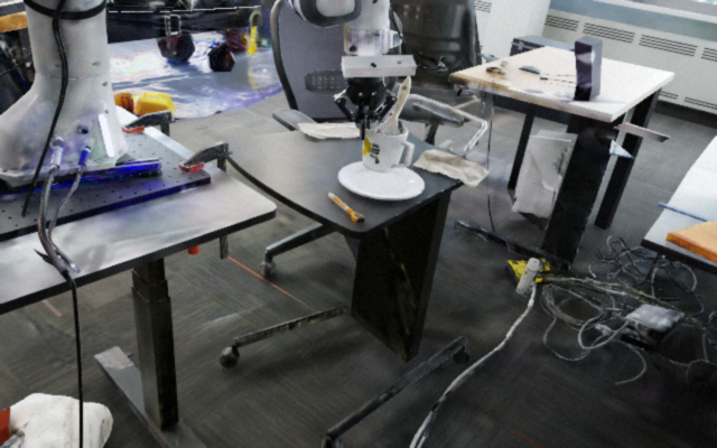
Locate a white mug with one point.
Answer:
(375,154)

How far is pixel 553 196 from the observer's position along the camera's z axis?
7.600 feet

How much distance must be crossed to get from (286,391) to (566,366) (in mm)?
906

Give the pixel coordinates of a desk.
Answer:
[604,103]

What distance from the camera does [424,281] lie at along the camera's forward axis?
1.544 meters

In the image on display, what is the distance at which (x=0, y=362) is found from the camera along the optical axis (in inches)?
63.62

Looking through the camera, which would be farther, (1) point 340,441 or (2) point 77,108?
(1) point 340,441

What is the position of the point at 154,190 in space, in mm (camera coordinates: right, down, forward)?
(-338, -55, 945)

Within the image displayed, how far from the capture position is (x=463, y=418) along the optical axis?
5.308ft

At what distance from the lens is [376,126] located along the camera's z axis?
123.6 centimetres

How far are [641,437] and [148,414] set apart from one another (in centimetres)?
134.8

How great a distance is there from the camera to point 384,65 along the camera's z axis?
40.70 inches

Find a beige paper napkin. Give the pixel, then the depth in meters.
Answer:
(444,165), 1.376 meters

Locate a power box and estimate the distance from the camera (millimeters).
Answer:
(658,319), 1963 millimeters

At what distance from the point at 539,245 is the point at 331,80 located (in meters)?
1.169

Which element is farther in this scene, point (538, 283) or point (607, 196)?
point (607, 196)

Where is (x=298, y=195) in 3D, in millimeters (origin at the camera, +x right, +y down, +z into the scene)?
(-123, -59, 1172)

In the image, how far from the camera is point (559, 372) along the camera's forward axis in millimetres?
1827

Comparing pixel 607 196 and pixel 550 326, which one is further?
pixel 607 196

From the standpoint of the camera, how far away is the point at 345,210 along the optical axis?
112.5 centimetres

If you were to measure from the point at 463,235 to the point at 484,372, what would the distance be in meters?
0.853
